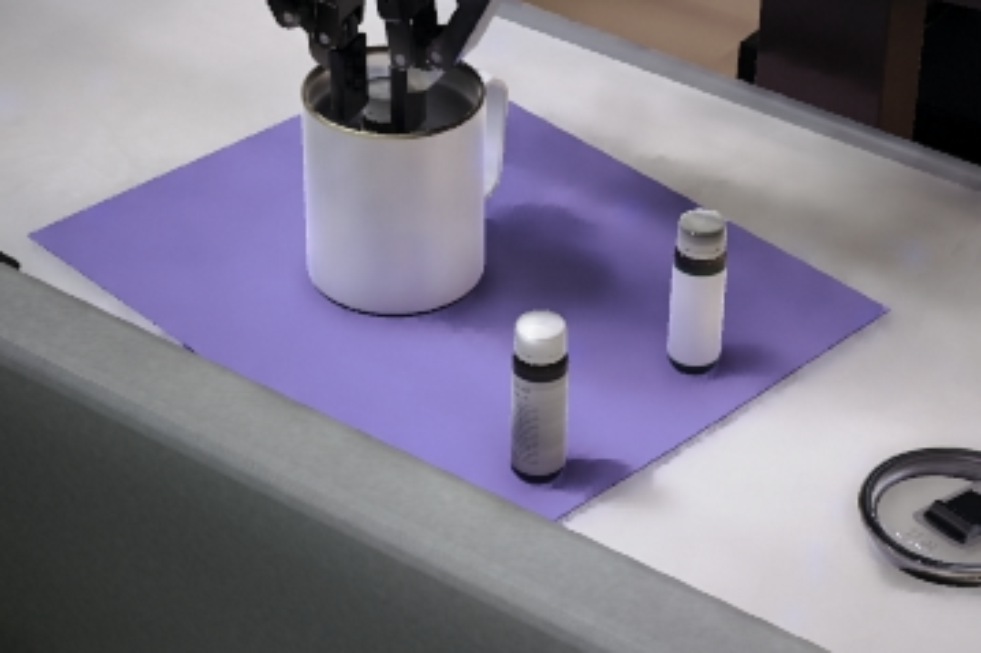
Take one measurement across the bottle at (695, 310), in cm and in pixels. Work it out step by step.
Physical span ≈ 2.4 cm
Edges: (669, 309), (723, 312)
Apparent span = √((723 − 669)² + (312 − 309)²) = 54 px
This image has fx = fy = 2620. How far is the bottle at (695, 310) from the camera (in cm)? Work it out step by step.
Depth = focal length × physical span / apparent span = 2620 × 2.4 / 54 = 116.4 cm
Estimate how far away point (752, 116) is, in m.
1.402
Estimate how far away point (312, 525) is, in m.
0.488
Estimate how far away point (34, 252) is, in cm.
125.9
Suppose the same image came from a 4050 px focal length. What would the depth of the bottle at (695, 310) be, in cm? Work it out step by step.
Depth = focal length × physical span / apparent span = 4050 × 2.4 / 54 = 180.0 cm
